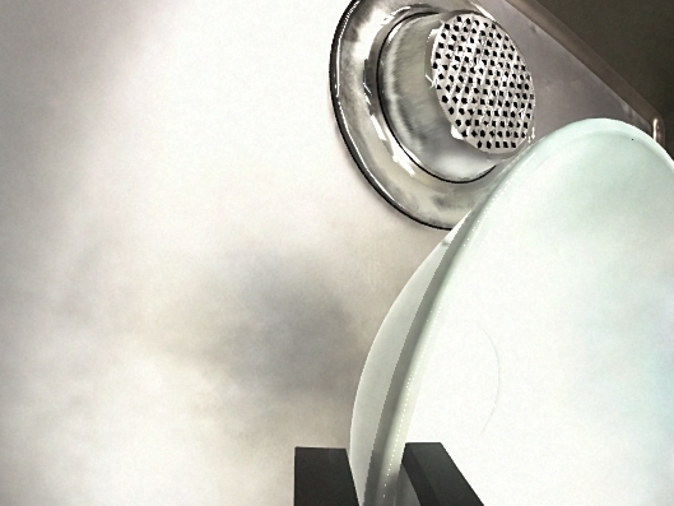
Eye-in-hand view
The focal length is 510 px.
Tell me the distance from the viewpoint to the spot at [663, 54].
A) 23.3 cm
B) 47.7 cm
A) 23.3 cm

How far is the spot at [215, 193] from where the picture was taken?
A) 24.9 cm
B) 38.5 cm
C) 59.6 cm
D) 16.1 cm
D) 16.1 cm

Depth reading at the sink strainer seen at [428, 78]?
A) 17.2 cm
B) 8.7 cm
A) 17.2 cm

